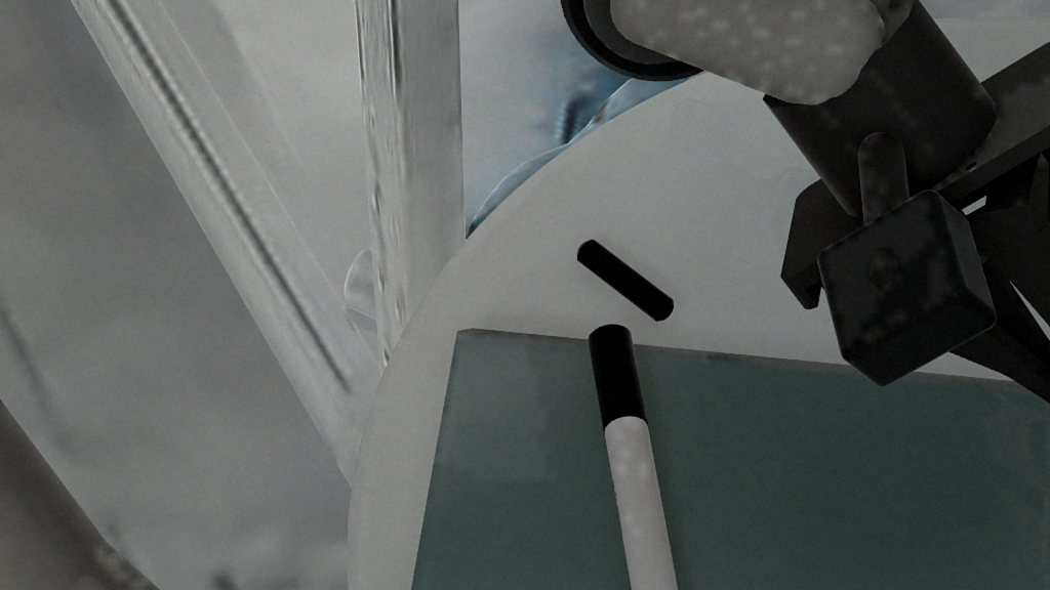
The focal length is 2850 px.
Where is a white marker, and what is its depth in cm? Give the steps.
Position in the image: (646, 516)
Edges: (617, 509), (661, 501)
Size in the image = √((661 − 617)² + (509 − 501)²) = 45 px
Actual size ≈ 1.5 cm
Distance from the camera = focal length × actual size / size in the image = 2850 × 1.5 / 45 = 95.0 cm
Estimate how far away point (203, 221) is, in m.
1.770
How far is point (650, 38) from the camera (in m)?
0.843
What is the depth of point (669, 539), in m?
0.957
